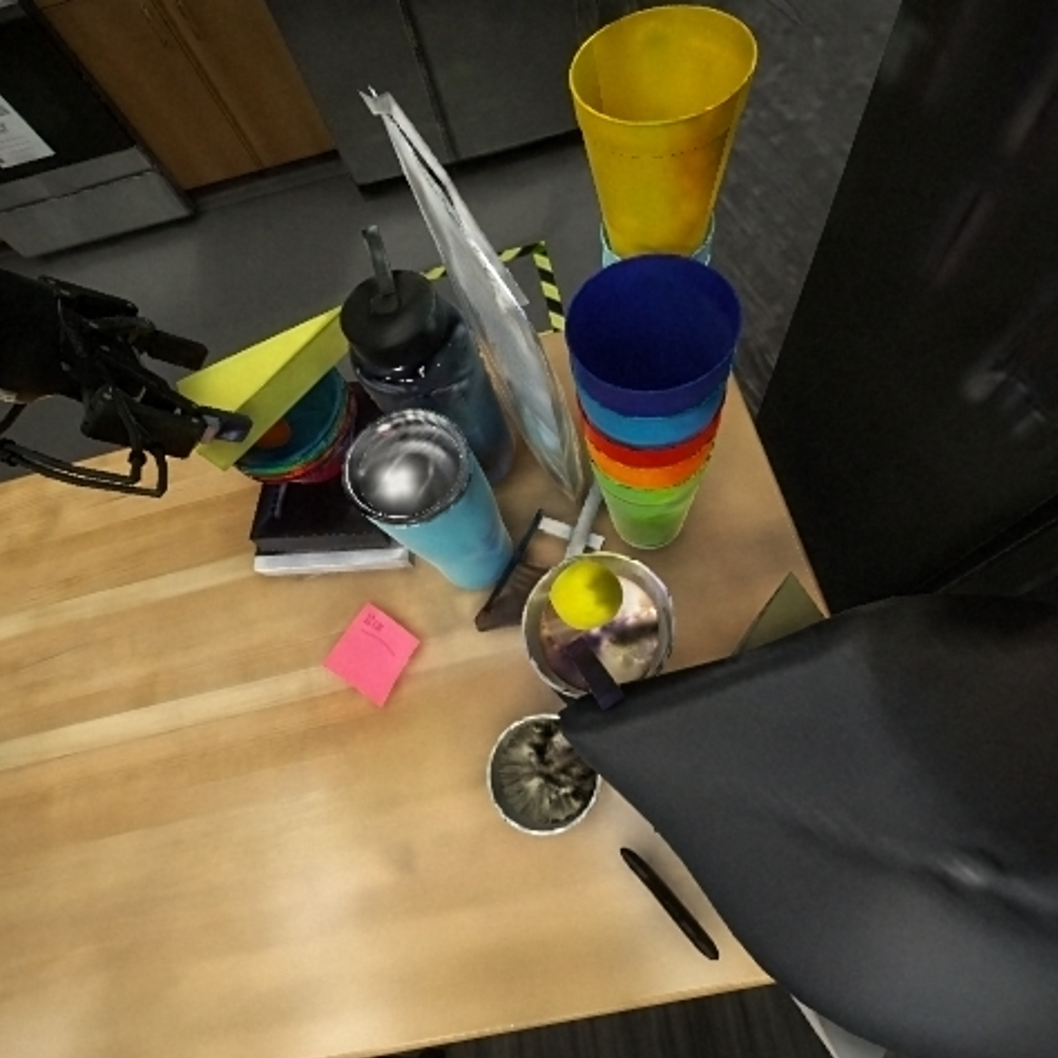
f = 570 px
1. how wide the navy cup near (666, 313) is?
Something like 0.090 metres.
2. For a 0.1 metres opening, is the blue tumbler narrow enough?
Yes
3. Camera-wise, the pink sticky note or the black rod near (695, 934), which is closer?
The black rod is the nearer one.
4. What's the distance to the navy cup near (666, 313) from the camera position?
About 0.335 metres.
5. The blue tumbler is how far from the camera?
The depth is 0.376 metres.
